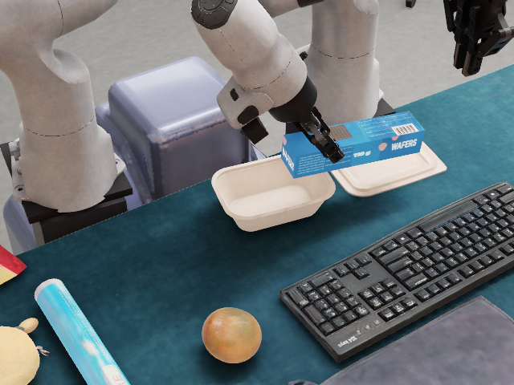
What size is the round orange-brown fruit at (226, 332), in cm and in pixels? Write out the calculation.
Physical size ≈ 7.9 cm
Edges: (204, 321), (258, 348)
Apparent size = √((258 − 204)² + (348 − 321)²) = 60 px
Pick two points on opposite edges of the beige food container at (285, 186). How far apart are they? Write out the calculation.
Physical size ≈ 18.2 cm
Edges: (220, 204), (330, 175)
Apparent size = √((330 − 220)² + (204 − 175)²) = 114 px
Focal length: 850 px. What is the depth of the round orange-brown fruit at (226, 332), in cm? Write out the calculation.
Depth = focal length × physical size / apparent size = 850 × 7.9 / 60 = 111.9 cm
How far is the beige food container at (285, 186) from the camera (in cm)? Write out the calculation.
Depth = focal length × physical size / apparent size = 850 × 18.2 / 114 = 135.7 cm
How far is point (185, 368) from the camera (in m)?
1.129
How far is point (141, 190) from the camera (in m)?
1.563
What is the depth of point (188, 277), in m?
1.251
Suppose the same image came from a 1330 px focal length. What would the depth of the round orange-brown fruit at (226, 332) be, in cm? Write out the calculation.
Depth = focal length × physical size / apparent size = 1330 × 7.9 / 60 = 175.1 cm
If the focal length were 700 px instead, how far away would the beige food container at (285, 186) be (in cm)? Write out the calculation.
Depth = focal length × physical size / apparent size = 700 × 18.2 / 114 = 111.8 cm
